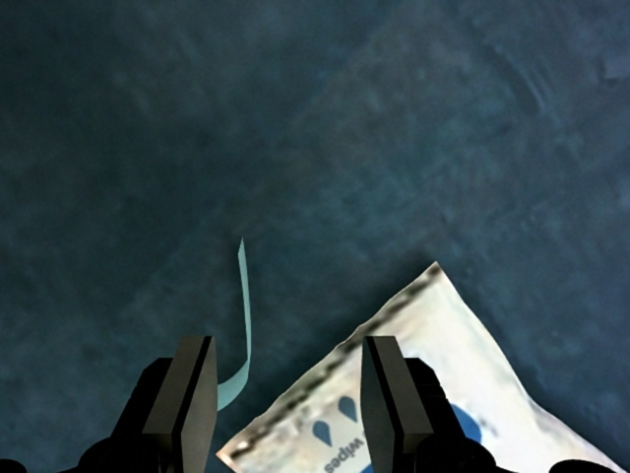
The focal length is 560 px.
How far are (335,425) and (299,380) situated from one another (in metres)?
0.021

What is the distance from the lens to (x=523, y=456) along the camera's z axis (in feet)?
0.709

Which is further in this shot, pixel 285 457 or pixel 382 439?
pixel 285 457

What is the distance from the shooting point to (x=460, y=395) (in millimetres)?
208

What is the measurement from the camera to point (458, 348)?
0.205m

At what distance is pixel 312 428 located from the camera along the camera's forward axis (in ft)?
0.710

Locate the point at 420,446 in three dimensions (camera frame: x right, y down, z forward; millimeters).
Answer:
(17, 33, 90)

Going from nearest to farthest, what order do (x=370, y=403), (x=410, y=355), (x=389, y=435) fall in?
(x=389, y=435) < (x=370, y=403) < (x=410, y=355)

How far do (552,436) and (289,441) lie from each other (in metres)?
0.101

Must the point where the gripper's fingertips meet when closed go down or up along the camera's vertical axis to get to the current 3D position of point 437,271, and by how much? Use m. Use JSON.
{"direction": "up", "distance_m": 0.021}

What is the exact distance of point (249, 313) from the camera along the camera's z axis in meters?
0.214

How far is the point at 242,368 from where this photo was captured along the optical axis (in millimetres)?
223

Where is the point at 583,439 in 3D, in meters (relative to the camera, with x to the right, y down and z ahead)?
(0.108, 0.082, 0.231)

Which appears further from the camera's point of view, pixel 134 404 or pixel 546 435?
pixel 546 435

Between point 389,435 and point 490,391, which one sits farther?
point 490,391

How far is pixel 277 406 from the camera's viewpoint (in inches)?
8.54

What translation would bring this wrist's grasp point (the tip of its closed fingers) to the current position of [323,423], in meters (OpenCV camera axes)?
(0.009, 0.038, 0.089)

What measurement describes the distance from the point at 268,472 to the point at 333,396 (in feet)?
0.145

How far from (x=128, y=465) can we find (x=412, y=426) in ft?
0.153

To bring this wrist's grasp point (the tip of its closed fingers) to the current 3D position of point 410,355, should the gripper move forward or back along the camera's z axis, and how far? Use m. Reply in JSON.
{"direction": "forward", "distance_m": 0.079}

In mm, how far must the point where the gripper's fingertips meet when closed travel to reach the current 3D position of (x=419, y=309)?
90

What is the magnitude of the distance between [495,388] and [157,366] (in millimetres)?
138

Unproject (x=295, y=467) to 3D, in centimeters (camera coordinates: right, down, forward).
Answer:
(-0.8, 9.1, 22.1)

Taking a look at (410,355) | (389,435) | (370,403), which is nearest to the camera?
(389,435)

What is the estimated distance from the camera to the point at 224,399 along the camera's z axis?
8.37 inches

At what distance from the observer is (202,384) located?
0.112 metres

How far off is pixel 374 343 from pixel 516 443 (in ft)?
0.407
